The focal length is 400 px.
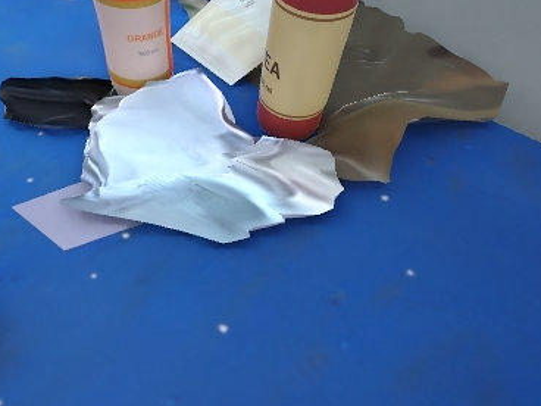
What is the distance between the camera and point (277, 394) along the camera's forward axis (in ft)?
0.883

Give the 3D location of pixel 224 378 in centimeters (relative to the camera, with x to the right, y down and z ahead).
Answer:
(-3.4, 12.6, 27.0)

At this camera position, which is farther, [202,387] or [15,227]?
[15,227]

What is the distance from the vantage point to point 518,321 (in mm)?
338

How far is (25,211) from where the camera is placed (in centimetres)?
32.9

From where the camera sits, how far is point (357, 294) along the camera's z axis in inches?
13.00

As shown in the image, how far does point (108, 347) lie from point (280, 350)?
0.415 ft

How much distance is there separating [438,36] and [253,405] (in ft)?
1.501

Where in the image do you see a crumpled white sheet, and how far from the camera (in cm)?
[205, 155], 37.4 cm

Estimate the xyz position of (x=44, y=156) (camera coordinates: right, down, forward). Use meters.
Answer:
(-0.219, -0.043, 0.372)

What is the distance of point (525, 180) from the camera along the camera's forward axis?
17.44 inches

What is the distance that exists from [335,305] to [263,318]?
0.060m

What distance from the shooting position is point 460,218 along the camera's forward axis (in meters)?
0.398

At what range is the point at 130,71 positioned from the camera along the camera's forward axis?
385 mm

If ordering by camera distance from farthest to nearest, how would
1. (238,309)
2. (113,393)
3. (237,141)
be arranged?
(237,141), (238,309), (113,393)

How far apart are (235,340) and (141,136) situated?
0.200 meters

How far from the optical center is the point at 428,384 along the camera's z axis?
0.959 feet

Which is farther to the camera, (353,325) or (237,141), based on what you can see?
(237,141)
